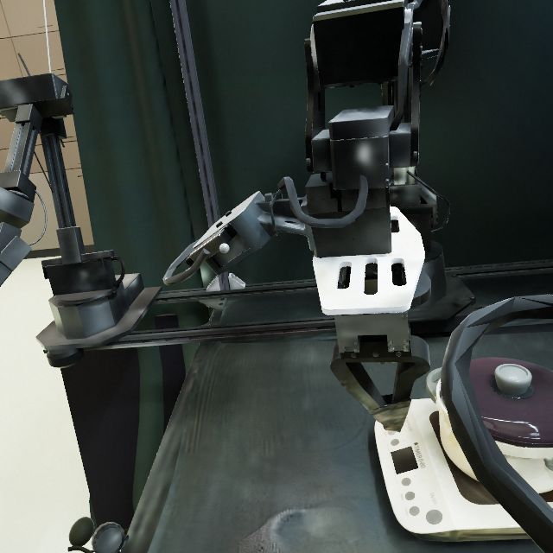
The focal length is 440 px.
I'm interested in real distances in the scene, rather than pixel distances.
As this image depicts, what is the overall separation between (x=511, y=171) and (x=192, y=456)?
2.264ft

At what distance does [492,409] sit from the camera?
13.65 inches

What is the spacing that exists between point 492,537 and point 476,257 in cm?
59.4

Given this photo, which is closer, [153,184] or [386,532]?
[386,532]

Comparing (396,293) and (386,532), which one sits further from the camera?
(386,532)

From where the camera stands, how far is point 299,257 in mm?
861

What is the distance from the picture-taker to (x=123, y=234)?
89.6 cm

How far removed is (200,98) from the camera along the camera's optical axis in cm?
74.2

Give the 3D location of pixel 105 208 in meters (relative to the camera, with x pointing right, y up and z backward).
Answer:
(-0.344, 0.137, -0.890)

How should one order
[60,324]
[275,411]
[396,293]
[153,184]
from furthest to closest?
[153,184] → [60,324] → [275,411] → [396,293]

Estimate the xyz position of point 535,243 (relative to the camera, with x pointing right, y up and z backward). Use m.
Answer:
(0.481, 0.062, -0.820)

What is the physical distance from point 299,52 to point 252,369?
52.1 cm

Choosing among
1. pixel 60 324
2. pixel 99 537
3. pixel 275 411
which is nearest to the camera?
pixel 99 537

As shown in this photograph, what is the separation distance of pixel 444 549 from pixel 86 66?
87.4cm

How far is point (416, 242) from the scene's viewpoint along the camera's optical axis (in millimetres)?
272

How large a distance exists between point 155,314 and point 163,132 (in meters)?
0.387

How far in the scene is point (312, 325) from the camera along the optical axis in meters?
0.694

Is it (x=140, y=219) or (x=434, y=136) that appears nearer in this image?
(x=434, y=136)

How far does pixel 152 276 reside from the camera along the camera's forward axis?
36.82 inches

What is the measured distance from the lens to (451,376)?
8.3 centimetres

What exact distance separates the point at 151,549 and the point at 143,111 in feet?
2.298

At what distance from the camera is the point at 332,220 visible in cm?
21.5

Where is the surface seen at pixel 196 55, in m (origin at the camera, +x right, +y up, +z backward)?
(-0.134, 0.369, -0.739)
